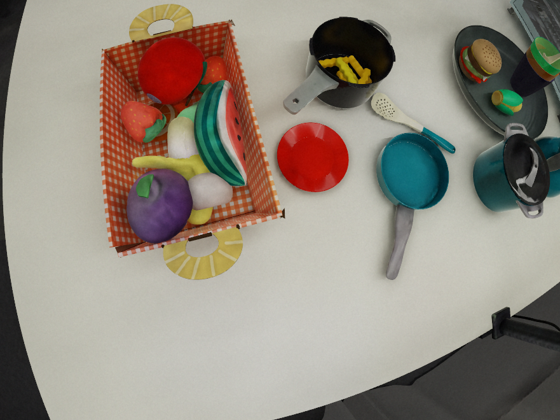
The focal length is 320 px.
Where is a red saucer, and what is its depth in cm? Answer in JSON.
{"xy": [316, 167], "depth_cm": 43.7}
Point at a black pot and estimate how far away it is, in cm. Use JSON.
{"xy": [377, 58], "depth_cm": 44.2}
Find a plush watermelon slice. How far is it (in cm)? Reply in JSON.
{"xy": [218, 111], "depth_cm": 34.0}
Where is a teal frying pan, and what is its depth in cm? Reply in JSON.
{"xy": [414, 185], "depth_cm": 44.7}
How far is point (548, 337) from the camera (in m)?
0.300
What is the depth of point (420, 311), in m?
0.407
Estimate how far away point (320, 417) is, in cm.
103.7
